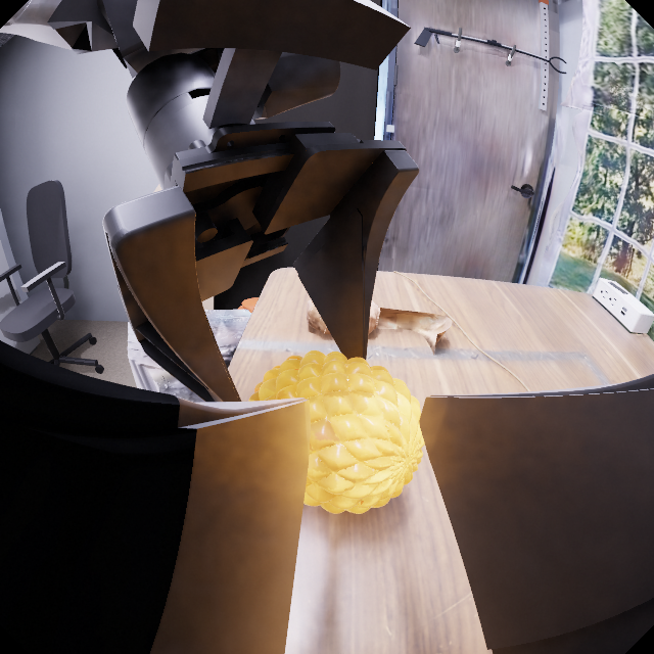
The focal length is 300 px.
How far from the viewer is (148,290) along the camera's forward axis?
0.233 feet

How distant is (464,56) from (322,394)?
1.797 metres

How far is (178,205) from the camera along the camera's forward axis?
0.061 metres

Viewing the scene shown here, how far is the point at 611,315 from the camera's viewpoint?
0.419m

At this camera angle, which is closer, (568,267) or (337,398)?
(337,398)

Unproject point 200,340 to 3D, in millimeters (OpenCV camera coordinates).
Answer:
(-42, 5, 96)

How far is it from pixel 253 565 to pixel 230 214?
12.7 centimetres

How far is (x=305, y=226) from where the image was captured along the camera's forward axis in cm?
163.4

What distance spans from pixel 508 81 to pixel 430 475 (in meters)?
1.840

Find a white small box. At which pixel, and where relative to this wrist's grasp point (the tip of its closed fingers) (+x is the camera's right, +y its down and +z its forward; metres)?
(634,308), offset (0.553, -0.059, 0.269)

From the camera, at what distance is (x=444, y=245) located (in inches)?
64.02

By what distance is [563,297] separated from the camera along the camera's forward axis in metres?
0.463

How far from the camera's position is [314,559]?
0.152 m

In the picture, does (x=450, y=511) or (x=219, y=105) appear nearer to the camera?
(x=450, y=511)

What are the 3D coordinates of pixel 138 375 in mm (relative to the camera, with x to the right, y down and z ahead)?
(-785, 202, 1093)

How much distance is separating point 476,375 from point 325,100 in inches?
59.86

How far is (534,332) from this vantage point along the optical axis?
14.30 inches

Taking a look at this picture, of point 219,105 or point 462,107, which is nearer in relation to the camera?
point 219,105
